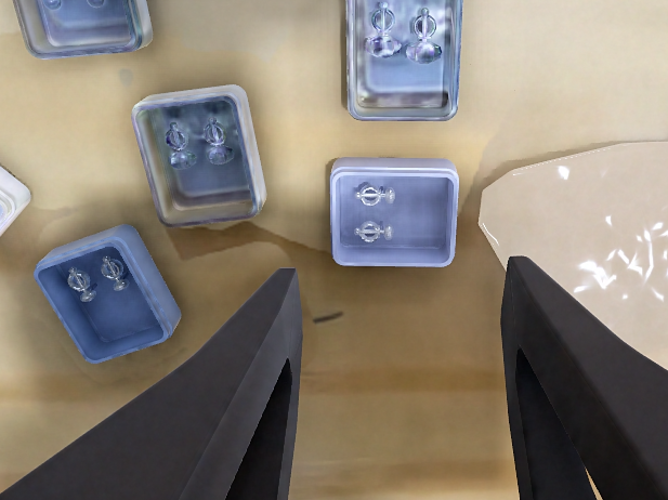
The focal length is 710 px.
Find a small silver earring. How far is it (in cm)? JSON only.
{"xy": [361, 195], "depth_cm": 14.0}
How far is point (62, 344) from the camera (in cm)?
16.0
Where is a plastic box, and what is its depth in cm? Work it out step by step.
Pixel: (419, 196)
Opposite edges: (330, 211), (456, 212)
Size in pixels = sqrt((456 - 330)**2 + (212 - 211)**2) = 126 px
Real size ~ 2.4 cm
Distance = focal length * real size / size in pixels = 710 * 2.4 / 126 = 13.5 cm
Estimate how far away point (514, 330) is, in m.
0.105
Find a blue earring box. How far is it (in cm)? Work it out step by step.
Pixel: (118, 274)
Opposite edges: (78, 240), (137, 350)
Size in pixels = sqrt((137 - 78)**2 + (350 - 240)**2) = 125 px
Real size ~ 2.6 cm
Distance = focal length * real size / size in pixels = 710 * 2.6 / 125 = 14.8 cm
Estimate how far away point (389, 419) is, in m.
0.169
